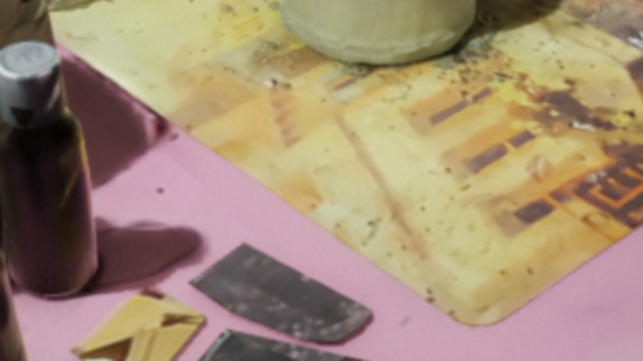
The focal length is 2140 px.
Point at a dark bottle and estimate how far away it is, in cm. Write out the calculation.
Position in the image: (45, 267)
Endpoints: (1, 210), (92, 197)
Apparent span = √((92 - 1)² + (210 - 197)²) = 92 px
True span ≈ 3.0 cm
Depth = focal length · true span / apparent span = 2140 · 3.0 / 92 = 69.8 cm
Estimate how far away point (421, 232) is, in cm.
72.9
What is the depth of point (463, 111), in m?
0.79
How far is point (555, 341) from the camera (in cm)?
68.2
